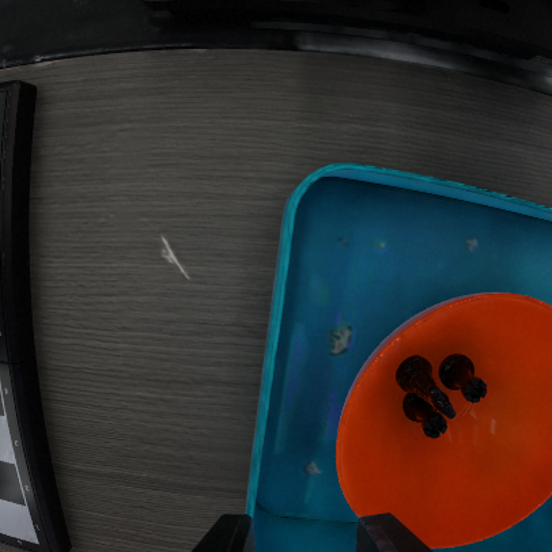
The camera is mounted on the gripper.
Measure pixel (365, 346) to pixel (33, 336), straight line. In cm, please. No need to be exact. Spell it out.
Seventeen centimetres
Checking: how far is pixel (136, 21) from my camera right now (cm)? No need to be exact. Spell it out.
Eighteen centimetres
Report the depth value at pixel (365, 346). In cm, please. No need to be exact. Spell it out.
Twenty centimetres
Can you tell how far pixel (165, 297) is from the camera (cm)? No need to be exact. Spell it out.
Twenty centimetres
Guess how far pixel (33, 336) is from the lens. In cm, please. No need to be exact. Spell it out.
Twenty centimetres
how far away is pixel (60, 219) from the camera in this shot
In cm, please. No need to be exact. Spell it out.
Twenty centimetres
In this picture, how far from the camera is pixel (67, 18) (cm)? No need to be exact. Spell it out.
Eighteen centimetres
